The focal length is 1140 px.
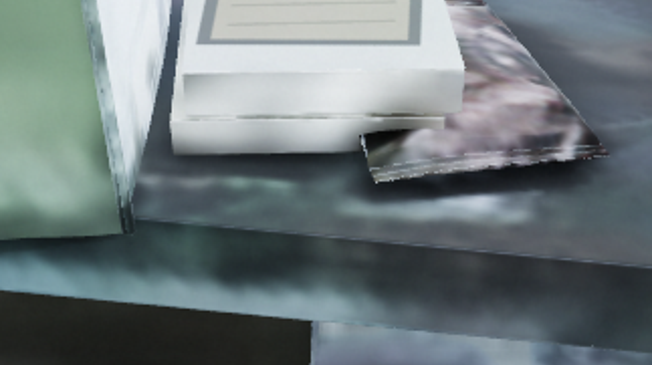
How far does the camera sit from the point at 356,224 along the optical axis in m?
0.50

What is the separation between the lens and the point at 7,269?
1.713ft

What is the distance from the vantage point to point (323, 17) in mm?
549

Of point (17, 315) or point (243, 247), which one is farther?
point (17, 315)

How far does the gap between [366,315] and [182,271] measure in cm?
8.5

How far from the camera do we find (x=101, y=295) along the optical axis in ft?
1.72

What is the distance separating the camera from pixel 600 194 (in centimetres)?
52.9

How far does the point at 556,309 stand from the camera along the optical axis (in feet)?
1.66

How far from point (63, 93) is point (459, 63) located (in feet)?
0.57

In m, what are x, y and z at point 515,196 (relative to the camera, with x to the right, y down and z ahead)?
(0.087, 0.007, 0.524)

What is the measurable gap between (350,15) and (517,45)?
102mm

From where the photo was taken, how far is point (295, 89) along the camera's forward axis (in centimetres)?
51.7

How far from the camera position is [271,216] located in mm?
503

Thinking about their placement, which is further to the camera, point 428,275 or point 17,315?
point 17,315

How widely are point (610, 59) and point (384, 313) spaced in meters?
0.22

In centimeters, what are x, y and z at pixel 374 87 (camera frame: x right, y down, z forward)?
(2.2, -4.3, 51.6)
